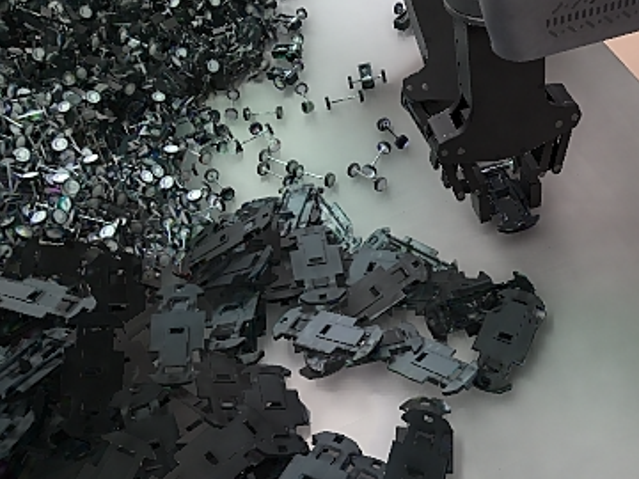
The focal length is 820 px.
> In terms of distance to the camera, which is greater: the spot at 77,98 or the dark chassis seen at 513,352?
the spot at 77,98
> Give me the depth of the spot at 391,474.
0.388 m
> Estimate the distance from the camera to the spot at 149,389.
0.430 m
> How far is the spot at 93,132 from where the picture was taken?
0.615 m
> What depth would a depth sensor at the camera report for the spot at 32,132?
0.574 m
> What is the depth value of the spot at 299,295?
0.488 m
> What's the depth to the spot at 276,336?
0.464 m
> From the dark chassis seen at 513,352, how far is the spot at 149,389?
0.193 m
